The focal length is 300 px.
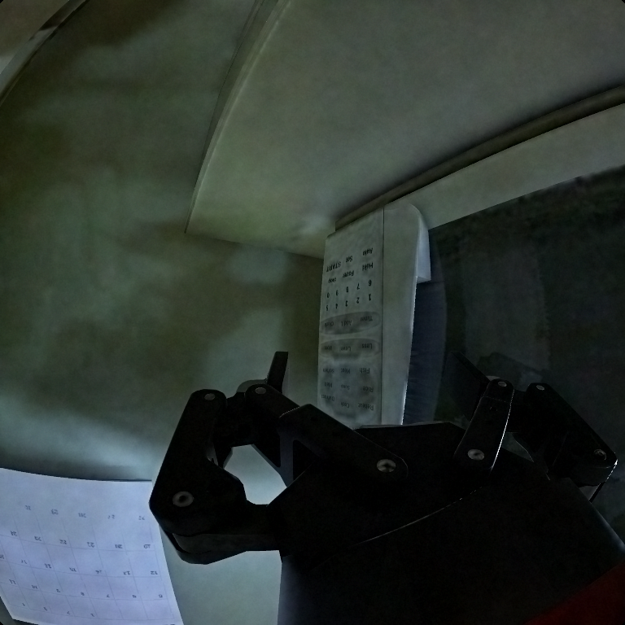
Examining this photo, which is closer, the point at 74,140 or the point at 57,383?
the point at 57,383

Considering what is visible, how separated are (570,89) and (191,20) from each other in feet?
2.336

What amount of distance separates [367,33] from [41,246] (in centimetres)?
40.9

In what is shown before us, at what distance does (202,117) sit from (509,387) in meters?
0.523

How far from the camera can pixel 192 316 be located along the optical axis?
36.4 cm

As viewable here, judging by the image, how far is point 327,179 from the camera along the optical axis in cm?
25.4

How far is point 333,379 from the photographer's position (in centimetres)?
27.6

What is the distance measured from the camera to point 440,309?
19.3 cm

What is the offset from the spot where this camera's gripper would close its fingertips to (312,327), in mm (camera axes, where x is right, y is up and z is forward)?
(-31, 4, 279)

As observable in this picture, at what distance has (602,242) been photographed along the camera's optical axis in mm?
100

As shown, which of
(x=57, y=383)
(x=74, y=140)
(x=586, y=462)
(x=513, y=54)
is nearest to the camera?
(x=586, y=462)

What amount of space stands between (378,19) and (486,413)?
0.179 meters

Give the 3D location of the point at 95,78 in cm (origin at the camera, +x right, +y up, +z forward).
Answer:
(-36.3, 39.1, 30.4)

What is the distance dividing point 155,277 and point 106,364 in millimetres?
125

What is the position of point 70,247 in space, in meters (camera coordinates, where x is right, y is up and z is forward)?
(-0.304, 0.081, 0.290)

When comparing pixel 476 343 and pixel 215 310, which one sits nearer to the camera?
pixel 476 343

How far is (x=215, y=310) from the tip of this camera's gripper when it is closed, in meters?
0.265

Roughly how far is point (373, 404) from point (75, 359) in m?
0.336

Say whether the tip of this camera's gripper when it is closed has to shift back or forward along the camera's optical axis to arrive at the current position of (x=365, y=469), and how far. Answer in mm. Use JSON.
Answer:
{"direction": "back", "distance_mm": 103}

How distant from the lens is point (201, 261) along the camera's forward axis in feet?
1.240

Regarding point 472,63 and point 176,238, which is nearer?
point 472,63

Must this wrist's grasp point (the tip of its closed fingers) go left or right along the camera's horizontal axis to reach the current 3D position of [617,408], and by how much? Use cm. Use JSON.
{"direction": "right", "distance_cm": 11.4}

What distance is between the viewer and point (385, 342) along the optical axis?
22.0 centimetres

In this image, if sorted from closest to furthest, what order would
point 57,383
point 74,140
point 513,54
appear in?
point 513,54 < point 57,383 < point 74,140

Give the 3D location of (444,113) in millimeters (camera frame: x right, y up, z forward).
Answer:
(88, 133, 158)

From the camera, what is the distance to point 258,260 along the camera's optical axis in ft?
1.375

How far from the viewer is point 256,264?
16.42 inches
